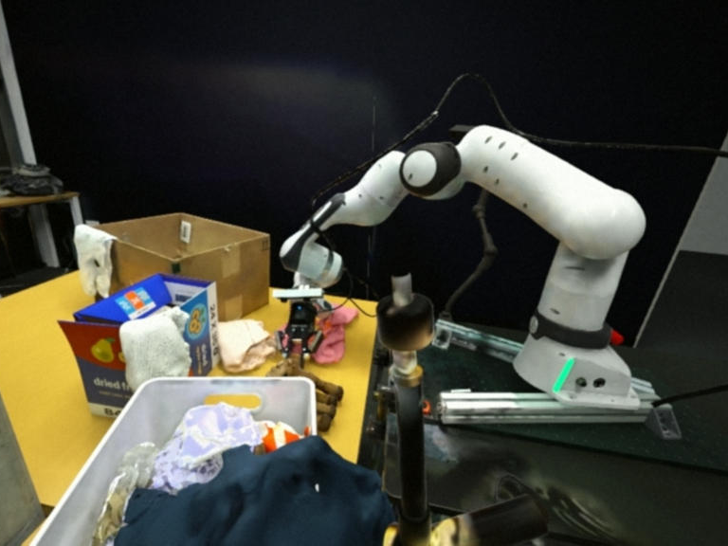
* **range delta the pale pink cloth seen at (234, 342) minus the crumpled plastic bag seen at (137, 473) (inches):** 16.6
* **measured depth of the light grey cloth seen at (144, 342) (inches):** 22.0
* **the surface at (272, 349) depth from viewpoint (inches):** 35.5
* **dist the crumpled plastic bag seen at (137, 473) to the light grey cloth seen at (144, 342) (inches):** 8.5
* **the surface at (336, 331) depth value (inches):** 40.6
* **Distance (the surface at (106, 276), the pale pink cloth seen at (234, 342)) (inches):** 18.6
